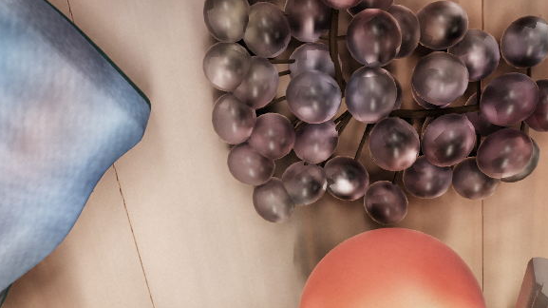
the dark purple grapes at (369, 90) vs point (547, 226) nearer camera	the dark purple grapes at (369, 90)
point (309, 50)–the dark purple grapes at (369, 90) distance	2.7 centimetres
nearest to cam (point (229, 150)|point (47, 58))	point (47, 58)
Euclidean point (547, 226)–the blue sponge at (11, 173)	22.9 centimetres
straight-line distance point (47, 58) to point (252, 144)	7.7 centimetres
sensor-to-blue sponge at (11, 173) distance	17.9 centimetres
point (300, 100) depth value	18.6 centimetres
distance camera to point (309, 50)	19.7 centimetres
